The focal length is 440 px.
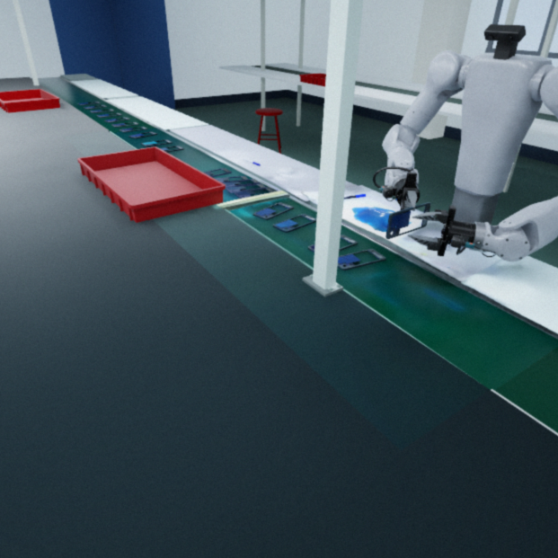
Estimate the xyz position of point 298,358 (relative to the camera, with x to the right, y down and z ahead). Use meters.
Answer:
(0.043, 0.174, 0.969)

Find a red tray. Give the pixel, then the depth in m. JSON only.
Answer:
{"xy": [185, 189], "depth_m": 1.863}

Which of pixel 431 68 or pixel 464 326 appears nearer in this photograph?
pixel 464 326

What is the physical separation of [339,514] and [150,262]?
35.71 inches

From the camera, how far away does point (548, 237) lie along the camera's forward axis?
116.1 centimetres

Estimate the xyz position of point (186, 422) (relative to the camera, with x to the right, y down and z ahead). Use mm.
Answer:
(-171, 266, 811)

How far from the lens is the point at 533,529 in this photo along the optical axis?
653mm

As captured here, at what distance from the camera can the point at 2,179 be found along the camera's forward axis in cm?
194.7

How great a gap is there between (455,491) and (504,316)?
584 mm

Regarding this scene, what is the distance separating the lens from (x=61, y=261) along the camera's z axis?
1323mm

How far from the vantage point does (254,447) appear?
76.7 cm

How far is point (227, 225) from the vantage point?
5.115 feet

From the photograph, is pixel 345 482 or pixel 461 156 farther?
pixel 461 156

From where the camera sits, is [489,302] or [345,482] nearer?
[345,482]

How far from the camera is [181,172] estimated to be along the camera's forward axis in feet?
6.521

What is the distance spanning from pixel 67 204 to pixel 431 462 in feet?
5.136

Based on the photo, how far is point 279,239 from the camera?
4.950 ft

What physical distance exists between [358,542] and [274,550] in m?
0.121
